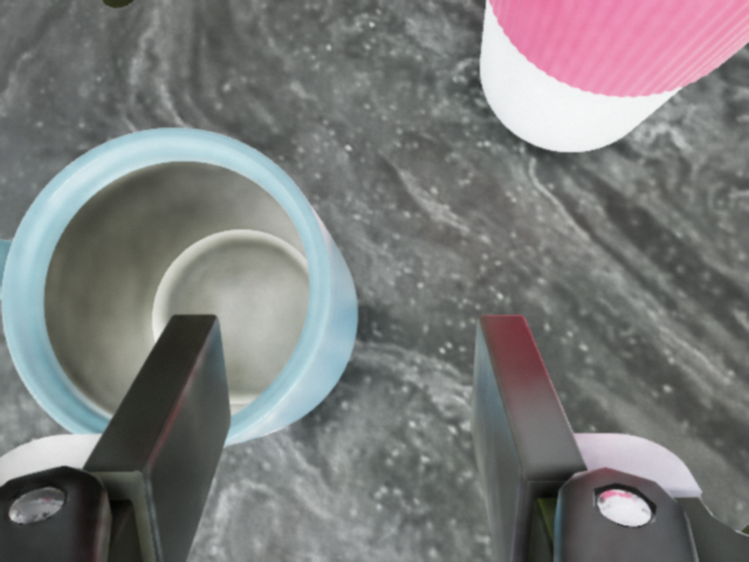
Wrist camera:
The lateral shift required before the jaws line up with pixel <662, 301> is 10.9 cm to the right.
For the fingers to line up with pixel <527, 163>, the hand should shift 6.2 cm to the right.
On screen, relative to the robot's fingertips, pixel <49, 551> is lower.
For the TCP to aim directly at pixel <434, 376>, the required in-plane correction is 2.6 cm to the right and 7.2 cm down.
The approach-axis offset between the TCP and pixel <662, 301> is 12.2 cm.
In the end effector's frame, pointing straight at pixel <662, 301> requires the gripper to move down.
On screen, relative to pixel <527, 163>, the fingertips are lower.
